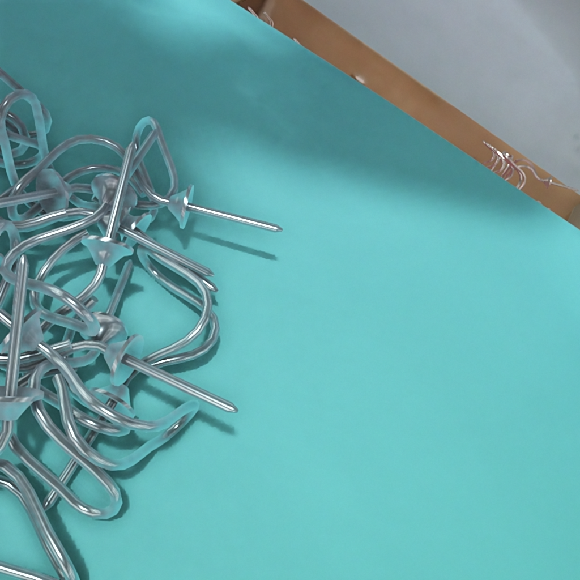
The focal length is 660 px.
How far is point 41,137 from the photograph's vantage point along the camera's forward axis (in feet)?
0.611

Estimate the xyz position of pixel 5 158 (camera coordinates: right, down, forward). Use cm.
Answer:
(-7.6, -3.5, 17.8)

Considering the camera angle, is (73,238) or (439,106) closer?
(73,238)

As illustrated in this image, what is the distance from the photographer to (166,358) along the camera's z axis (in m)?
0.168

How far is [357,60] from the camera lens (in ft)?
2.975

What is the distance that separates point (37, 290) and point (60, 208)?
0.120 ft

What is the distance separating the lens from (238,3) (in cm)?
86.9

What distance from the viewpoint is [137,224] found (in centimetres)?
18.4

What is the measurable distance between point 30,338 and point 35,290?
11 mm

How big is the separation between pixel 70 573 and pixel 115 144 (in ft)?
0.374

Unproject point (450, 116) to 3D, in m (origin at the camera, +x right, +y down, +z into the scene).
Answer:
(0.212, -0.229, 0.873)

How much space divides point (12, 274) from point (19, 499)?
1.97 inches

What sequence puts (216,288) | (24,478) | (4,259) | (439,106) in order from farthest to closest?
(439,106)
(216,288)
(4,259)
(24,478)

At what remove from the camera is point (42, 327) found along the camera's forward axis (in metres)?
0.160

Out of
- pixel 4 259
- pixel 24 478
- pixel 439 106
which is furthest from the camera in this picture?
pixel 439 106

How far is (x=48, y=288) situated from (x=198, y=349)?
0.143 ft

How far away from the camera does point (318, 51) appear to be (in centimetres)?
93.6

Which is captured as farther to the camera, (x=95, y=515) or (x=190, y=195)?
(x=190, y=195)

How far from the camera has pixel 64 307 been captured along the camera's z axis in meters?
0.160

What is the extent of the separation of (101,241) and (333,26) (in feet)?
2.695

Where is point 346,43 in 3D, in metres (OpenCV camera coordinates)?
(0.077, -0.335, 0.900)

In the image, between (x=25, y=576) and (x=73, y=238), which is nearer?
(x=25, y=576)

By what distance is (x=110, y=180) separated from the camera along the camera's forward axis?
17.1cm
